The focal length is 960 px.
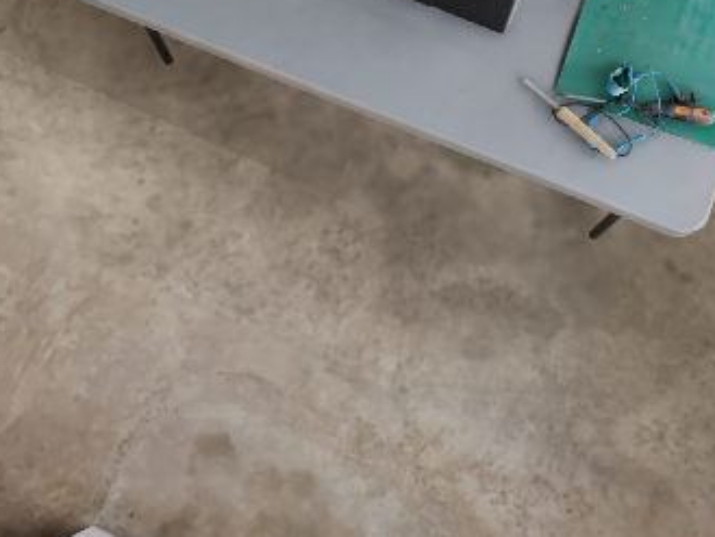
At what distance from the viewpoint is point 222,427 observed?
2.24 metres

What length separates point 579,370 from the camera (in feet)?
7.37

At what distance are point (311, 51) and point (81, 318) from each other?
3.270ft

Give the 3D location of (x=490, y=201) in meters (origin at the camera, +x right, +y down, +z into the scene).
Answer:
(0.318, -0.163, 2.291)

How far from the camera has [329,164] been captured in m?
2.31

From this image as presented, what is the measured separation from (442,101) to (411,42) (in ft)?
0.38

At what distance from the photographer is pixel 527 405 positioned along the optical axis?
2.24 meters

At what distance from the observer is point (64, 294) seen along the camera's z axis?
7.480 ft

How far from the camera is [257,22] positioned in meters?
1.60

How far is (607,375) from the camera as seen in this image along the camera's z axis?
224.3cm

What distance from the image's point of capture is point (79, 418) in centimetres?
224.4

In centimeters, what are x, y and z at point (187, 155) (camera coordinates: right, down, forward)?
(-40.6, -27.4, 231.2)

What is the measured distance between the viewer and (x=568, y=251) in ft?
7.46

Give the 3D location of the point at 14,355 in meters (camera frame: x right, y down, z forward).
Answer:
(-0.780, 0.191, 2.264)
